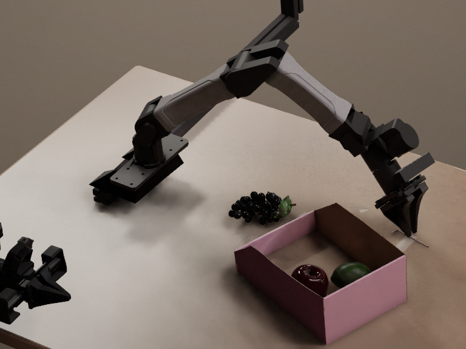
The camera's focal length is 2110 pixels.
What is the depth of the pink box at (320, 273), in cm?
432.6
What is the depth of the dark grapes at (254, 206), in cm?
448.4
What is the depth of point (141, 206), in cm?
454.4
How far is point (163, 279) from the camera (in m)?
4.340
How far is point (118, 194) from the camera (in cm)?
452.2
